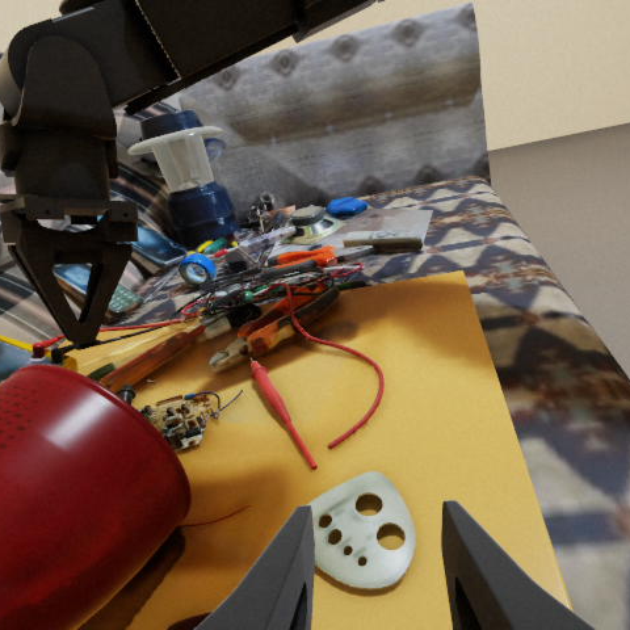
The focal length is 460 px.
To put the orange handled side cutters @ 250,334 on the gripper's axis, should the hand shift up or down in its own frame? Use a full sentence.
For pointing at the orange handled side cutters @ 250,334, the required vertical shift in gripper coordinates is down.
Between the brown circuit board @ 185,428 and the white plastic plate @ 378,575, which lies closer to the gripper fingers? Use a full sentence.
Of the brown circuit board @ 185,428 and the white plastic plate @ 378,575, the one the claw is nearest to is the white plastic plate.
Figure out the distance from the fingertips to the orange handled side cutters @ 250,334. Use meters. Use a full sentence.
The orange handled side cutters @ 250,334 sit 0.356m from the gripper's fingertips.
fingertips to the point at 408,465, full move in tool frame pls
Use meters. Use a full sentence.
The hand-frame displacement from the fingertips to the point at 408,465 is 0.026m to the right, 0.102m down and 0.147m forward.
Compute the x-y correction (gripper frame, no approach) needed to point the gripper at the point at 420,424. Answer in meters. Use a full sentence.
In the gripper's frame, pointing the fingers straight at the point at 420,424 calls for a shift of 0.037m to the right and 0.095m down.
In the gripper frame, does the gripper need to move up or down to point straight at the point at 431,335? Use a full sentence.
For pointing at the point at 431,335, the required vertical shift in the gripper frame is down.
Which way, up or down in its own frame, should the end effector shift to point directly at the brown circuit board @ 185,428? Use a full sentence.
In gripper coordinates, pointing straight at the brown circuit board @ 185,428 requires the gripper to move down.
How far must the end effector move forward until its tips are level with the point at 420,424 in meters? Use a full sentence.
Along where the gripper points, the separation between its tips and the point at 420,424 is 0.179m.
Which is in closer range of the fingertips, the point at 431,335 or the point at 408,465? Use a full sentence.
For the point at 431,335 versus the point at 408,465, the item nearer the tool tip is the point at 408,465.
